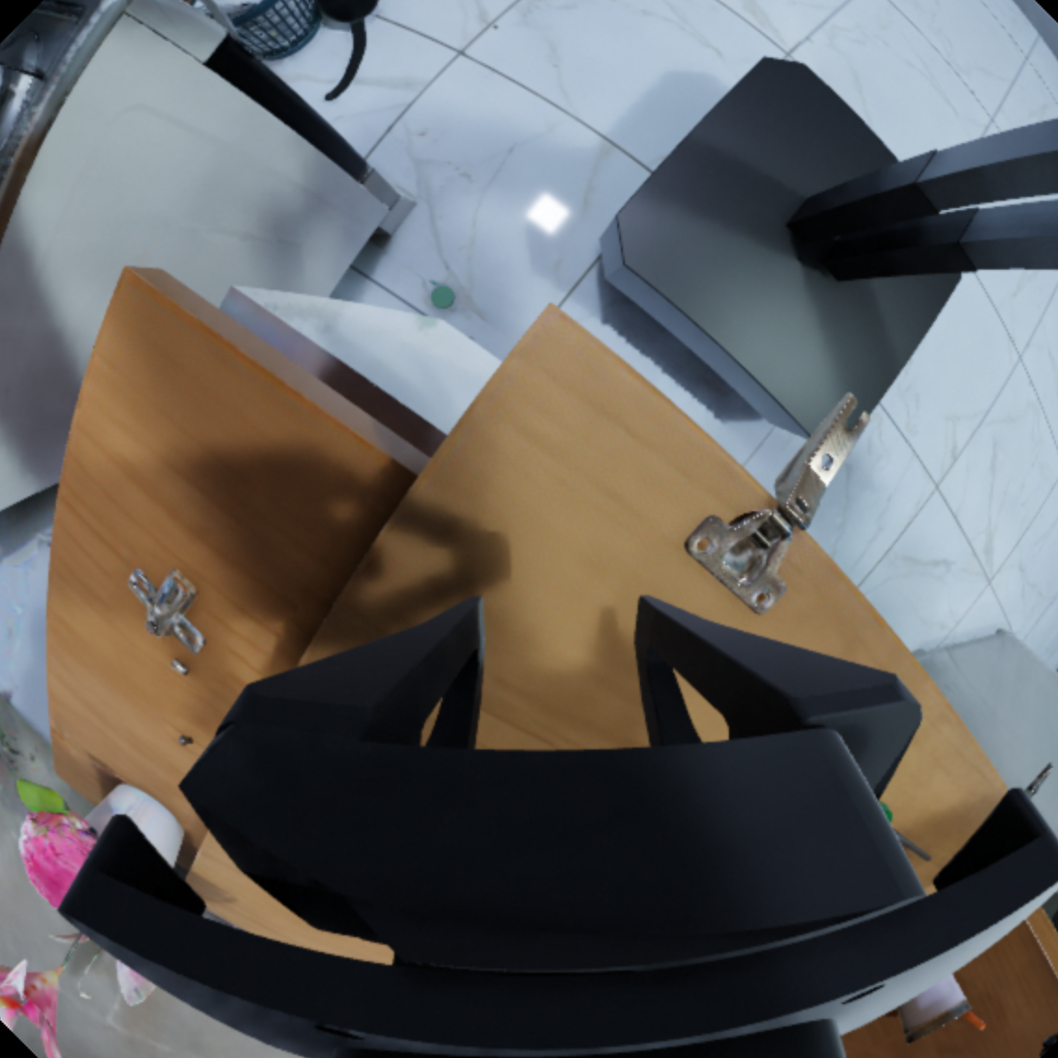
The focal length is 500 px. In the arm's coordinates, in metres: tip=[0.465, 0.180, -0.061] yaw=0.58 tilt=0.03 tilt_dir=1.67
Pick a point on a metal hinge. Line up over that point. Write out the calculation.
Metal hinge: at (765, 547)
Spot straight below the gripper: (554, 558)
Error right in the picture: about 0.073 m
Error up in the picture: about 0.002 m
Picture right, in the arm's axes = (cos(yaw), sin(yaw)) = (cos(0.58), sin(0.58)) = (0.836, 0.548)
Picture up, in the arm's axes = (-sin(yaw), cos(yaw)) = (-0.548, 0.836)
Move = error right * picture right + error up * picture up = 0.073 * (0.836, 0.548) + 0.002 * (-0.548, 0.836) = (0.060, 0.042) m
Goal = tip + move = (0.465, 0.180) + (0.060, 0.042) = (0.525, 0.222) m
Distance to move = sqrt(0.060^2 + 0.042^2) = 0.073 m
Lined up already (within 0.02 m)? 0.073 >= 0.02, so no
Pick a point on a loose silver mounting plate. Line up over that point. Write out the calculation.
Loose silver mounting plate: at (171, 608)
Spot straight below the gripper: (554, 558)
Error right in the picture: about -0.166 m
Error up in the picture: about -0.030 m
Picture right, in the arm's axes = (cos(yaw), sin(yaw)) = (cos(0.58), sin(0.58)) = (0.836, 0.548)
Picture up, in the arm's axes = (-sin(yaw), cos(yaw)) = (-0.548, 0.836)
Move = error right * picture right + error up * picture up = -0.166 * (0.836, 0.548) + (-0.030) * (-0.548, 0.836) = (-0.122, -0.116) m
Goal = tip + move = (0.465, 0.180) + (-0.122, -0.116) = (0.343, 0.064) m
Distance to move = sqrt((-0.122)^2 + (-0.116)^2) = 0.168 m
Lined up already (within 0.02 m)? 0.168 >= 0.02, so no
